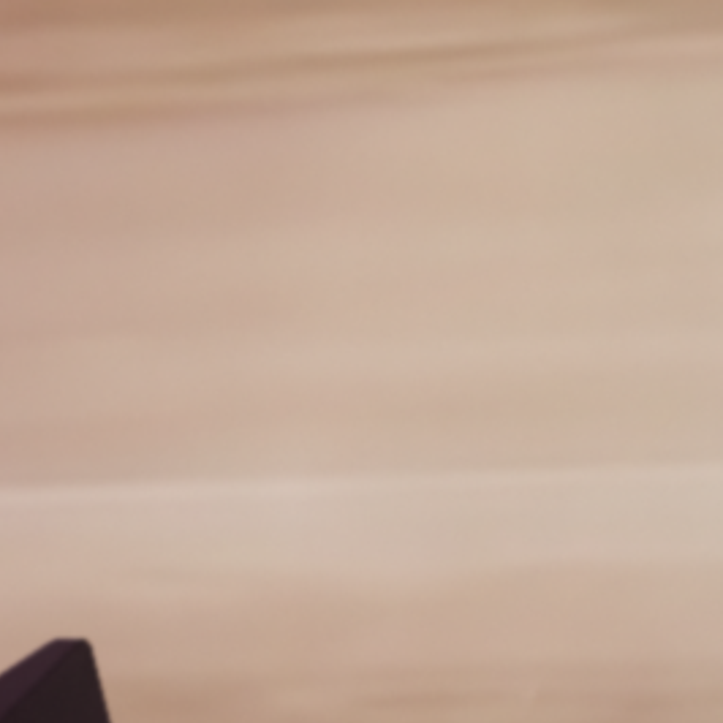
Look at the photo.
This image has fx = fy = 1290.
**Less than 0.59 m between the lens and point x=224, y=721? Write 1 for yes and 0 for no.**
1

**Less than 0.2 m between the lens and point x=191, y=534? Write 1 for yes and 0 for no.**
0

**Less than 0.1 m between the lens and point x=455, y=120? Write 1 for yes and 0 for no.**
0

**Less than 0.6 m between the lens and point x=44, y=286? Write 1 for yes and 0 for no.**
1

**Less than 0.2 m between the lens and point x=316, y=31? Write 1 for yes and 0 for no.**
0

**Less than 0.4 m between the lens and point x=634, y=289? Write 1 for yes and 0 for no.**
1

